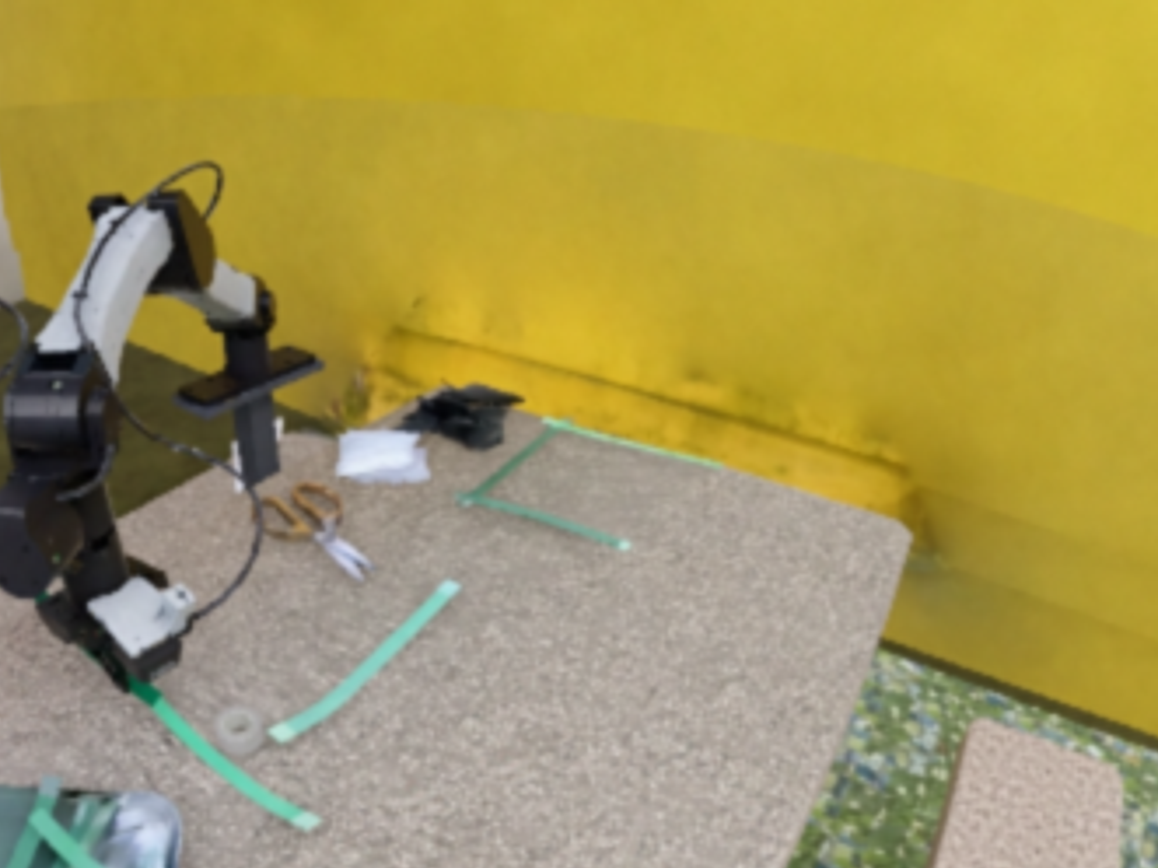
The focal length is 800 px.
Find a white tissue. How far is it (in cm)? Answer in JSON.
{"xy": [386, 460], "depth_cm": 102.4}
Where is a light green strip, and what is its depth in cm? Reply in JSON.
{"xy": [449, 589], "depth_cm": 80.2}
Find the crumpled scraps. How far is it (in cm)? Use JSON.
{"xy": [148, 852], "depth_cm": 49.2}
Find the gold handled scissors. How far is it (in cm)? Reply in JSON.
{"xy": [302, 533], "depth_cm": 88.1}
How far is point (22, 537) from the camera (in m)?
0.466
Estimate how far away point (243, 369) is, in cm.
102.9
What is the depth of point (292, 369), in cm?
108.4
